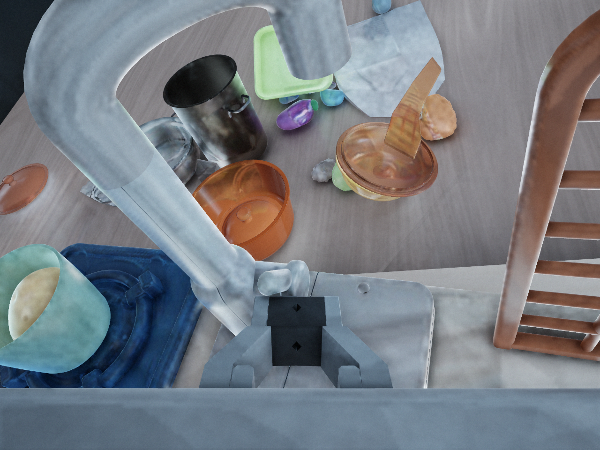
Not the pixel distance, the real one: how far is the tall pot near x=239, y=131 from the toy aubergine near x=302, y=114? In m, please. Approx. 0.072 metres.
So how far away from us is the orange disc near x=13, y=199 in this picture? In m, please. Approx. 0.510 metres.
Report the depth value at the tall pot near x=239, y=131. In m, please. Approx. 0.398 metres.
